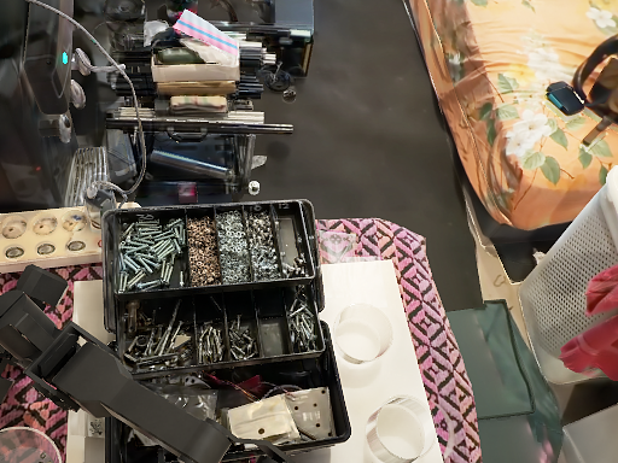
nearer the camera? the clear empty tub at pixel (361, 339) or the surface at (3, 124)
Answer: surface at (3, 124)
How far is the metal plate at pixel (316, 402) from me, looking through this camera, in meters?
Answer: 0.85
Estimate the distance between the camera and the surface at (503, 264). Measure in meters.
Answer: 1.97
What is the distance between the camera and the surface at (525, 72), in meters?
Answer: 1.95
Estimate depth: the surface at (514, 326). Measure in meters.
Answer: 1.88
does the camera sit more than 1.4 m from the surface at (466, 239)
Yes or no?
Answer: Yes.
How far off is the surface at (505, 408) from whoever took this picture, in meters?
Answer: 1.73
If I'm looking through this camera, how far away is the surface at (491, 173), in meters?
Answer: 1.92
